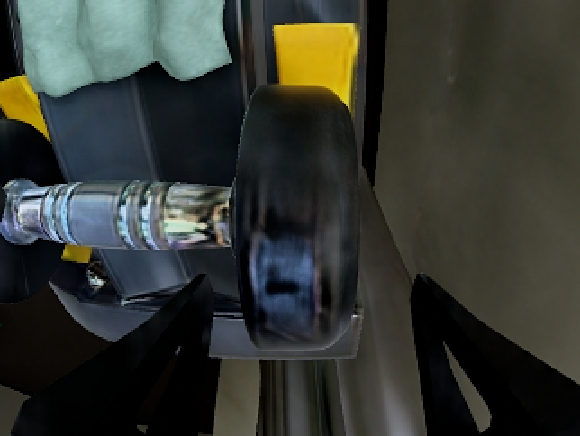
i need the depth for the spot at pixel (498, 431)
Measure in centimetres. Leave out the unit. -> 5.0
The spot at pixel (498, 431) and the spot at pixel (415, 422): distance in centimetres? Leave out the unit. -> 38.4
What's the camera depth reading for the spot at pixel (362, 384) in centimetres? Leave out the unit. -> 42.9
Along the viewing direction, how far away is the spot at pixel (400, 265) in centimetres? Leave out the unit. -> 62.1
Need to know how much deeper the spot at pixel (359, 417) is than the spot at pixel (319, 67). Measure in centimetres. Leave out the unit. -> 25.5
